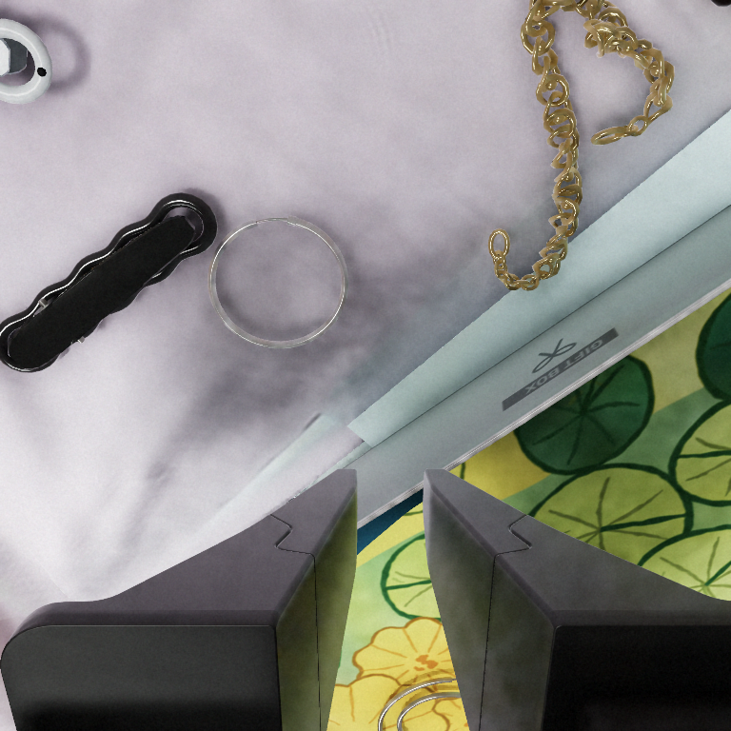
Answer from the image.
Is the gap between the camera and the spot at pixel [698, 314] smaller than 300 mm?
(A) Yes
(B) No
(A) Yes

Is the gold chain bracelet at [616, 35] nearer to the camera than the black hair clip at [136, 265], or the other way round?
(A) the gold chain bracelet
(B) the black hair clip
(A) the gold chain bracelet

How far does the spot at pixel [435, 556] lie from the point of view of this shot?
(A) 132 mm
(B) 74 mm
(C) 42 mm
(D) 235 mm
(A) 132 mm

